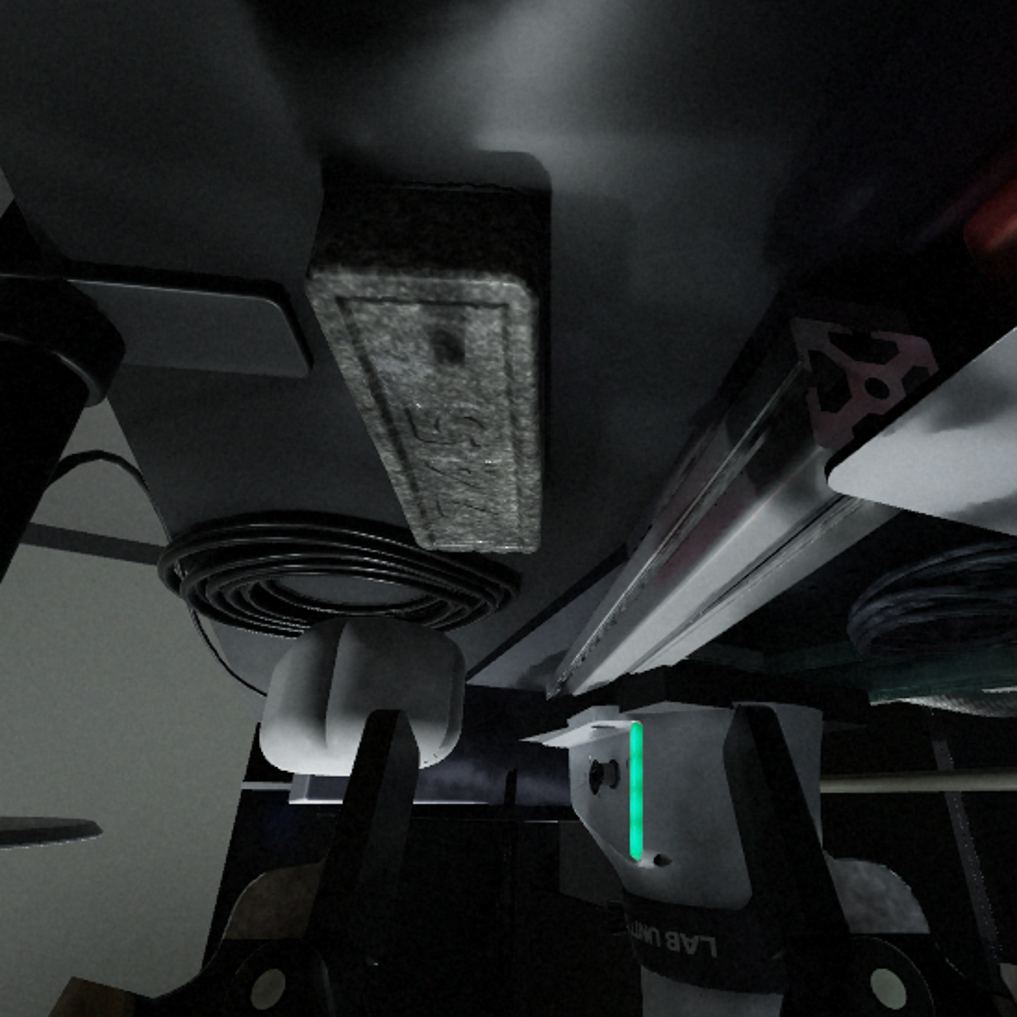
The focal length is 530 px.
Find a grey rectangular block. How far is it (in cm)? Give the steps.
Pixel: (467, 365)
Edge pixels: (337, 364), (544, 364)
Size in pixels = 544 - 337 = 207 px
True size: about 5.0 cm
Distance from the camera = focal length * true size / size in pixels = 530 * 5.0 / 207 = 12.8 cm
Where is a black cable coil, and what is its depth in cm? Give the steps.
Pixel: (452, 612)
Edge pixels: (163, 581), (503, 569)
Size in pixels = sqrt((503 - 163)^2 + (581 - 569)^2) = 340 px
True size: about 19.5 cm
Distance from the camera = focal length * true size / size in pixels = 530 * 19.5 / 340 = 30.4 cm
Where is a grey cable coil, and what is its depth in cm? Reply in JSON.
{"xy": [882, 614], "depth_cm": 26.9}
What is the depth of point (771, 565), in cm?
17.3
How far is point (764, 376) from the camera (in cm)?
14.1
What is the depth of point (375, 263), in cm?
10.6
